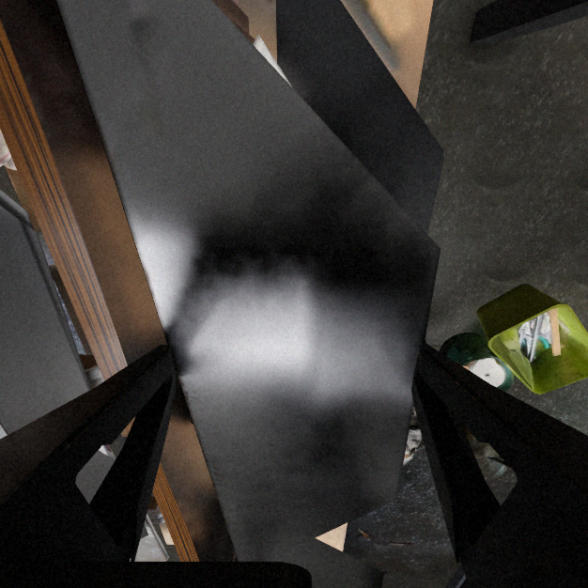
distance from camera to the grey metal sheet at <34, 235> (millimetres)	181
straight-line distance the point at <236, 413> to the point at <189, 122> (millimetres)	109
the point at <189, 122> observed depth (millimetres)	83
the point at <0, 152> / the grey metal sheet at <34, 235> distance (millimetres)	49
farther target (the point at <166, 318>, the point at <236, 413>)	point at <236, 413>
